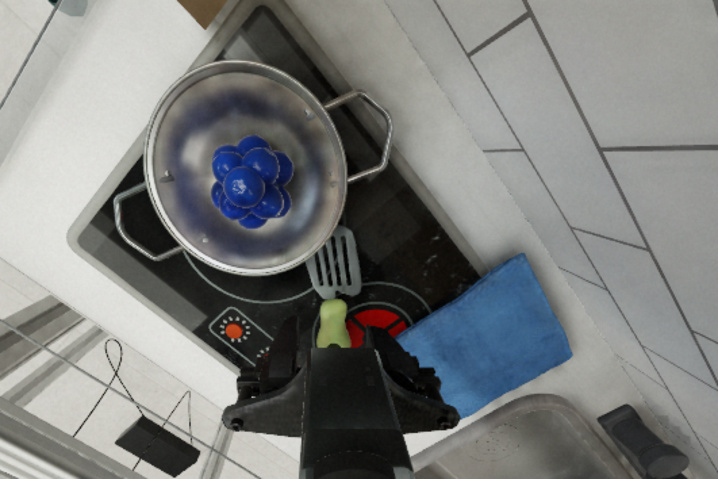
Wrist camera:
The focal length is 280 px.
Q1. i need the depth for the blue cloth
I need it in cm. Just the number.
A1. 19.3

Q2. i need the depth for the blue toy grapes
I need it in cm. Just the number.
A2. 13.3

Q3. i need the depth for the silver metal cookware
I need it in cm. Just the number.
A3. 13.4

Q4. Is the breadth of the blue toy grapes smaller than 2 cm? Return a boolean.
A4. false

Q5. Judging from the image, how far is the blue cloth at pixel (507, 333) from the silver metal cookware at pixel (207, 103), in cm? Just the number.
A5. 23.1

